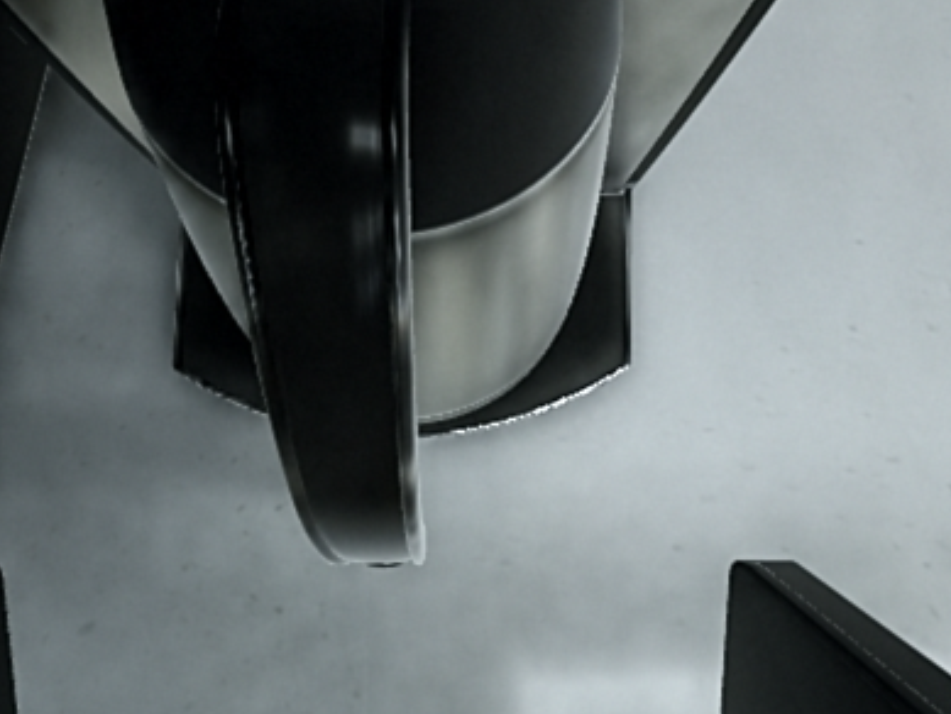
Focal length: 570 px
depth reading for point (947,570): 9.6 in
left or right from the fingertips to point (323,612): left
point (947,570) side relative to gripper (left/right): right
Camera frame vertical offset sign from the tool axis for point (323,612): down
